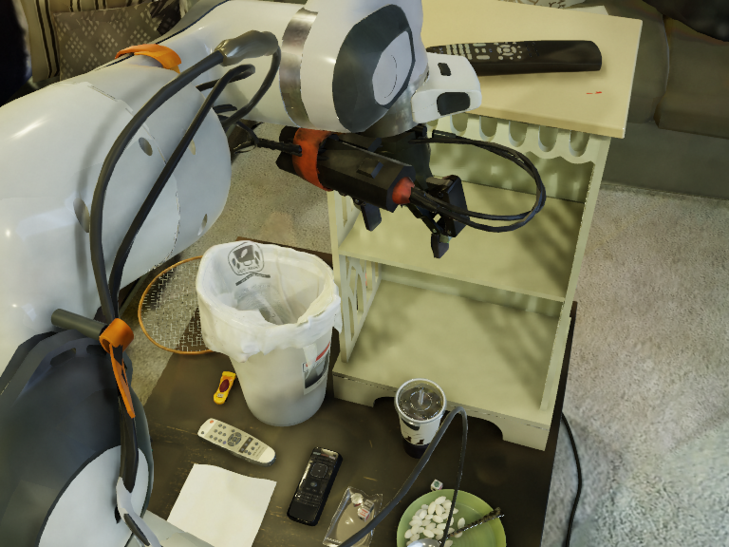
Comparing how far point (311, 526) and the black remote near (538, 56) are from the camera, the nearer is the black remote near (538, 56).
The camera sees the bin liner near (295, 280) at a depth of 1.5 metres.
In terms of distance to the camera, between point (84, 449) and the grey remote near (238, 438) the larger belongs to the grey remote near (238, 438).
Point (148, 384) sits 2.1 metres from the camera.
